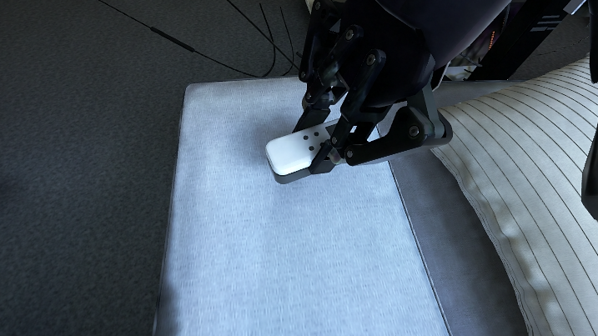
Q: closer one? the spot at pixel column 199, row 68 / the spot at pixel column 432, row 272
A: Going with the spot at pixel column 432, row 272.
Q: Tell me if the spot at pixel column 9, row 246 is farther away than the spot at pixel column 430, row 60. True or false?
A: True.
Q: Depth reading at the spot at pixel column 506, row 254?
A: I'd say 251 mm.
Q: Estimate depth: the spot at pixel column 591, row 31.
A: Close to 90 mm.
Q: Are the camera and the spot at pixel column 220, row 193 separated by more than 100 mm? True or false?
A: True.
Q: How much is the distance from the spot at pixel column 9, row 246 to the spot at pixel column 220, row 193?
A: Roughly 836 mm.
Q: Kindly provide the distance between the spot at pixel column 591, row 31 and the spot at pixel column 199, row 68.
A: Around 1161 mm, point to point.
